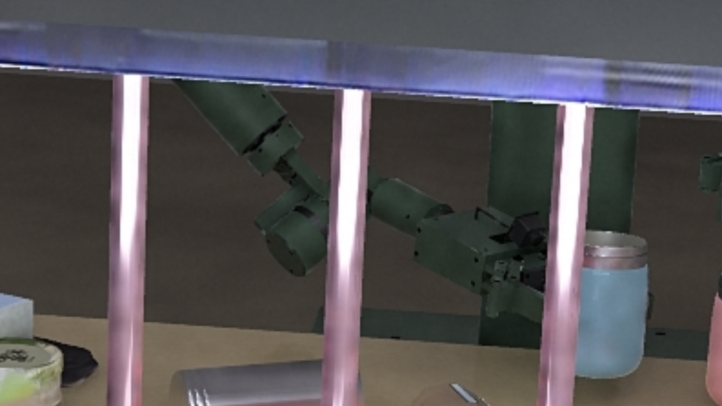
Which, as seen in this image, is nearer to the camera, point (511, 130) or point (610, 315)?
point (610, 315)

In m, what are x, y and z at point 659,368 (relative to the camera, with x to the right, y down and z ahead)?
(0.273, 0.152, 2.527)

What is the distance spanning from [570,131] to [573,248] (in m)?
0.072

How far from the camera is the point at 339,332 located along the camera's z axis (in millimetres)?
1676

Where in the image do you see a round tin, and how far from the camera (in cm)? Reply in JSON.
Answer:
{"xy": [44, 395], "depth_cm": 234.4}

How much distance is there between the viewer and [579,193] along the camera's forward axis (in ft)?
5.385

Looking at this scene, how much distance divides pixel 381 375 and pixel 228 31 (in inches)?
40.55

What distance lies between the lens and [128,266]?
167.6 centimetres

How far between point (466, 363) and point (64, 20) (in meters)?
1.093

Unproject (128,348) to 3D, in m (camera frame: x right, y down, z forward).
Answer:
(-0.142, 0.089, 1.690)

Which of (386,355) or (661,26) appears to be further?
(386,355)

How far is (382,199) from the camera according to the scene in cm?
260.5

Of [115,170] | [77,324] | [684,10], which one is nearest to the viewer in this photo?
[684,10]

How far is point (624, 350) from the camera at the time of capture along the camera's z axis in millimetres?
2400

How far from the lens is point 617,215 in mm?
2735

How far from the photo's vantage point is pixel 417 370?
2.492 m

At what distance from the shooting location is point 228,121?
262.1 centimetres

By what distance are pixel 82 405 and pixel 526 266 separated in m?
0.416
